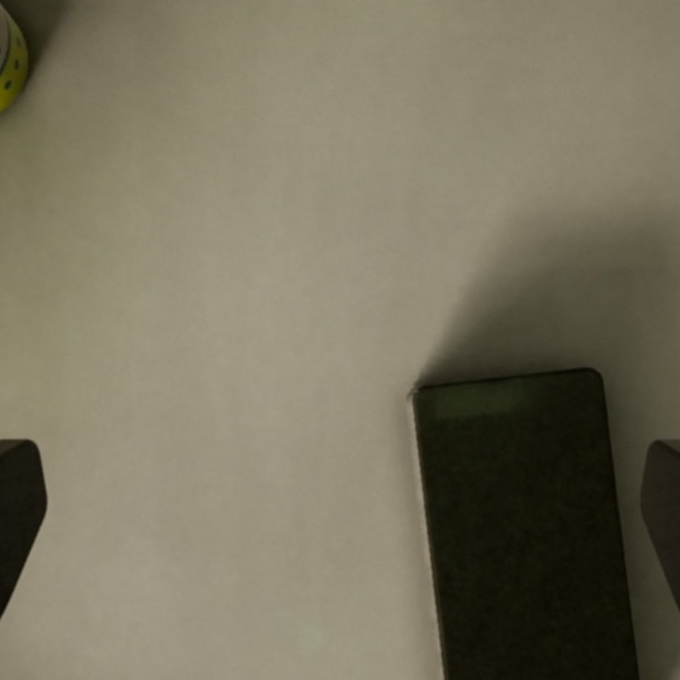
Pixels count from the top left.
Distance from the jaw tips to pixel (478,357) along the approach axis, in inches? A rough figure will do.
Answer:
That'd be 5 in.
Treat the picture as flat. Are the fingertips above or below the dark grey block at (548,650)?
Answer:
The fingertips appear above the dark grey block at (548,650) in the picture.
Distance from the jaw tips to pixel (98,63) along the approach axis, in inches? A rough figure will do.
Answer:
That'd be 6 in.
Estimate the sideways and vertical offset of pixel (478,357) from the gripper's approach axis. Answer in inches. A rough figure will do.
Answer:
It's 2 in to the right and 1 in down.
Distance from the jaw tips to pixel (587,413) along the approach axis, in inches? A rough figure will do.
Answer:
That'd be 3 in.
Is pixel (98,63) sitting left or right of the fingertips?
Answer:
Left, no doubt.
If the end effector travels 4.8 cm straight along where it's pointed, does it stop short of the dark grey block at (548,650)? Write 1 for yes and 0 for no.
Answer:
1
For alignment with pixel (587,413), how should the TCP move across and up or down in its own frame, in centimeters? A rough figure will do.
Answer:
In the tool frame, pointing the fingers straight at pixel (587,413) calls for a shift of 6 cm to the right and 3 cm down.
